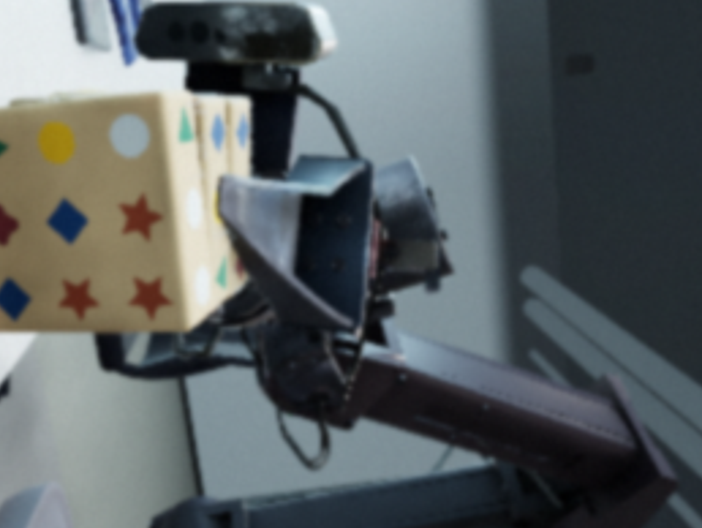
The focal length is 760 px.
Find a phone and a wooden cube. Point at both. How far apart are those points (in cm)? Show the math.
Phone: at (91, 17), depth ≈ 89.5 cm
Wooden cube: at (69, 183), depth ≈ 18.1 cm
Offset across the image ≈ 26.9 cm
Depth offset = 89.5 − 18.1 = 71.4 cm
Distance = √(offset across the image² + depth offset²) = √(26.9² + 71.4²) = 76.3 cm
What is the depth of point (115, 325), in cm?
18.4
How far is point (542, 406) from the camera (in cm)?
45.4
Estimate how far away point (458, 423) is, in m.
0.448
